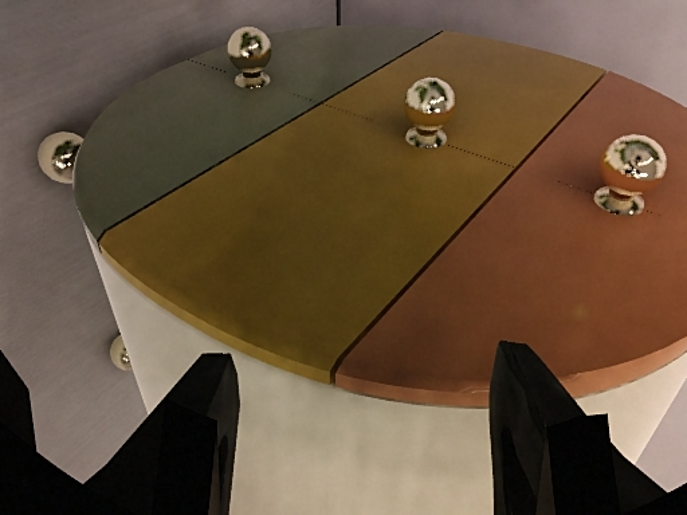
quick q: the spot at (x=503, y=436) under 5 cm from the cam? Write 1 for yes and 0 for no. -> 0
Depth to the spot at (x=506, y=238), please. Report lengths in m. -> approx. 0.180 m
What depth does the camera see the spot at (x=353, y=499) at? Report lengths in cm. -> approx. 17.7 cm
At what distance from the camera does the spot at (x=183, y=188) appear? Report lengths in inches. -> approx. 7.8 in
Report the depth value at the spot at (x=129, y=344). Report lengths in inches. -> approx. 8.4 in
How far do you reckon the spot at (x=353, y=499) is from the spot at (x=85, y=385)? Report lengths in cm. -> approx. 21.5 cm
